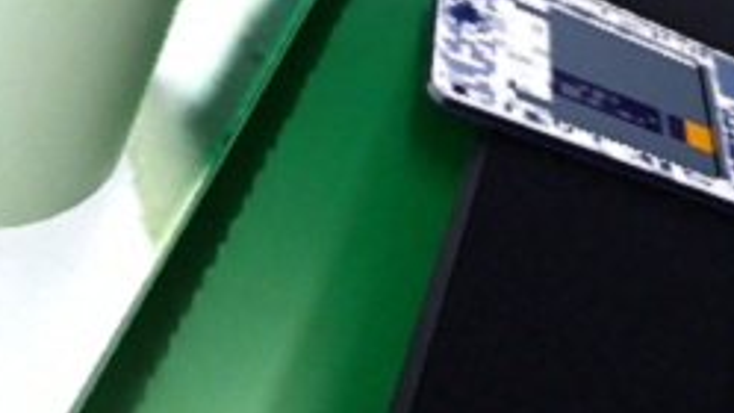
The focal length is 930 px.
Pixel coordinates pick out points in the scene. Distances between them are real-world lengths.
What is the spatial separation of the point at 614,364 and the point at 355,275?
79 mm

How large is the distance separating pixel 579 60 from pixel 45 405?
22.1 cm

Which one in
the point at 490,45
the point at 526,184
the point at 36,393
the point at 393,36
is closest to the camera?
the point at 36,393

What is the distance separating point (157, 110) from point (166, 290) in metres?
0.053

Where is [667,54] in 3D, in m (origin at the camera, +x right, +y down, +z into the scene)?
(0.119, -0.060, 0.355)

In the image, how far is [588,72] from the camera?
329 mm

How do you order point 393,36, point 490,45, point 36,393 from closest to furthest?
point 36,393, point 490,45, point 393,36

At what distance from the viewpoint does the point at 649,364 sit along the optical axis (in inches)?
10.71

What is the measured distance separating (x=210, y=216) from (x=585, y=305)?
4.37 inches

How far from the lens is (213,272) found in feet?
0.847

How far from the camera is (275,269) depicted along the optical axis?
26.6cm

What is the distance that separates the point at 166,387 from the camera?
0.238m

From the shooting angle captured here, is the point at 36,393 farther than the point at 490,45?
No

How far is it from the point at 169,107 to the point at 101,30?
0.071 metres

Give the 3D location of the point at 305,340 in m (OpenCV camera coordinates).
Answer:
(-0.016, 0.036, 0.258)

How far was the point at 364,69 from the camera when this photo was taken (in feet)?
1.048

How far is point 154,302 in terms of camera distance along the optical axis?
248 mm

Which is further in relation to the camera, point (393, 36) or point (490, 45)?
point (393, 36)

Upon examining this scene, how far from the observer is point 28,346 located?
0.183 metres

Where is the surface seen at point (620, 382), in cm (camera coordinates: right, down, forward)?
(7.3, 5.1, 26.4)

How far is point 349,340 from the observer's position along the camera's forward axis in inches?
10.35
